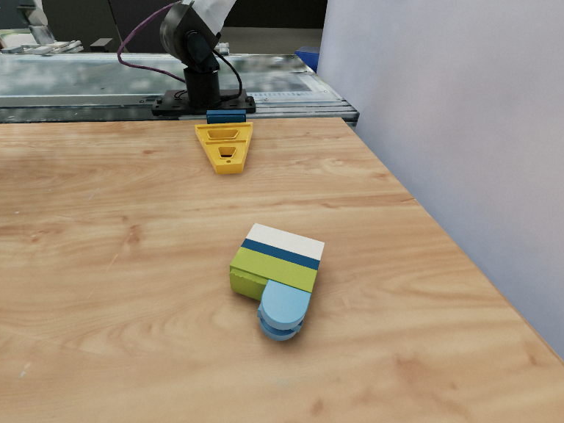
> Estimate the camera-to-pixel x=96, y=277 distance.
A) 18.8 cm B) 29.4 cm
A
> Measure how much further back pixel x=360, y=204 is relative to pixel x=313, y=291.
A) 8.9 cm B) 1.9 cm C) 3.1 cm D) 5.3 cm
A
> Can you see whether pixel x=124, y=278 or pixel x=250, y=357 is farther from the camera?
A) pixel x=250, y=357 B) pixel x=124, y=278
B
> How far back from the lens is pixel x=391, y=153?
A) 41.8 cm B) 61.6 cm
A
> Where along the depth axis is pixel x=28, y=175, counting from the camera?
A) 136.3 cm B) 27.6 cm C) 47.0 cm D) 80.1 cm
B
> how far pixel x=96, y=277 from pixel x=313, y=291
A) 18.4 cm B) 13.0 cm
A
